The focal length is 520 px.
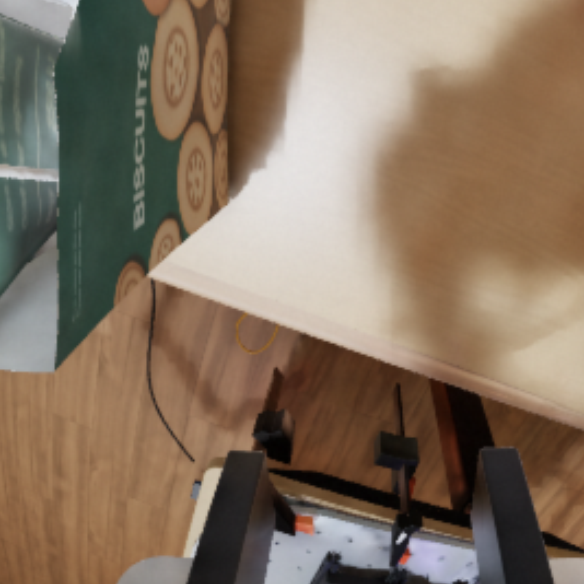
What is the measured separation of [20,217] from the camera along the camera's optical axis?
0.248 meters

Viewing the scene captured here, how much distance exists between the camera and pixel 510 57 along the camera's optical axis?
35.7cm

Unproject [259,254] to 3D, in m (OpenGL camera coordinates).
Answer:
(-0.029, 0.032, -0.453)

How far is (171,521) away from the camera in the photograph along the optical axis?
1748 millimetres

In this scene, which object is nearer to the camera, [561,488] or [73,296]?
[73,296]

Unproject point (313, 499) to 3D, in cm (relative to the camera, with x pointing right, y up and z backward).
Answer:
(2.0, -22.6, -54.1)

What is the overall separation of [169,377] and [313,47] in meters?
1.239

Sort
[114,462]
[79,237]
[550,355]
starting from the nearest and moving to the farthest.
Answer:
[79,237] → [550,355] → [114,462]

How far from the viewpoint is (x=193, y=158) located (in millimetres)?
341

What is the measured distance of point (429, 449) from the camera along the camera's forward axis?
1.471m

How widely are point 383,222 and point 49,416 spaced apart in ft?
5.131

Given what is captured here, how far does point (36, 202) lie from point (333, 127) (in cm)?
23.5

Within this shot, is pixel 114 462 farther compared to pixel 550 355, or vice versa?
pixel 114 462

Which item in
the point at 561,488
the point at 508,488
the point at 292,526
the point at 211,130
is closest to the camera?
the point at 508,488

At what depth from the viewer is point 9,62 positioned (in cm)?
22.8

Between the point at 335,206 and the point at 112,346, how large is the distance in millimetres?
1198

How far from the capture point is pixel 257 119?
407 mm

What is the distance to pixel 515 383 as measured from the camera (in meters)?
0.472

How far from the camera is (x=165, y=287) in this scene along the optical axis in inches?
53.71

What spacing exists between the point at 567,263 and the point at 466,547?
35.0cm

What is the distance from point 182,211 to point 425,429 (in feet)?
4.206

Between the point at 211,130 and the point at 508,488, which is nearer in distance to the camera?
the point at 508,488

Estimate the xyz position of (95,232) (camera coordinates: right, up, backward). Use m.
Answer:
(-0.082, 0.025, -0.209)
